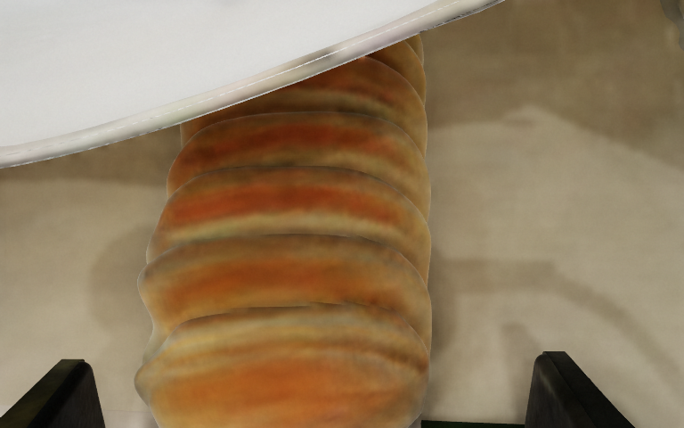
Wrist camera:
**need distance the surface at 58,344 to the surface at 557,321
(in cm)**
about 12.4 cm

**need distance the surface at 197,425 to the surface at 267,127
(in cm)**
about 6.4 cm

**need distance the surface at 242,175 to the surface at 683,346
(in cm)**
about 11.2 cm

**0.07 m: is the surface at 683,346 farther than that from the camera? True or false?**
true

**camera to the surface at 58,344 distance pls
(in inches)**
about 6.9 in

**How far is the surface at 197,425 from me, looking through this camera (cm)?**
about 12.8 cm

